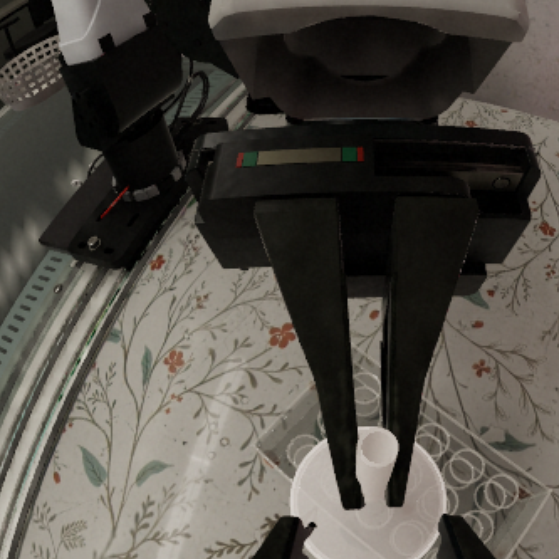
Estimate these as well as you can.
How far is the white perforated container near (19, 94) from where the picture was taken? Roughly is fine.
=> 59 cm
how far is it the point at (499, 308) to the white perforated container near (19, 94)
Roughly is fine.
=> 77 cm
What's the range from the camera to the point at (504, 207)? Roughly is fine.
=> 12 cm
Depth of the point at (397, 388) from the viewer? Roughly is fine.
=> 9 cm
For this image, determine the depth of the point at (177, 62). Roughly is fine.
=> 29 cm
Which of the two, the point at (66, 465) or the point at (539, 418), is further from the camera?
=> the point at (66, 465)
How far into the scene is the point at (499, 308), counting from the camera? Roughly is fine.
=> 26 cm
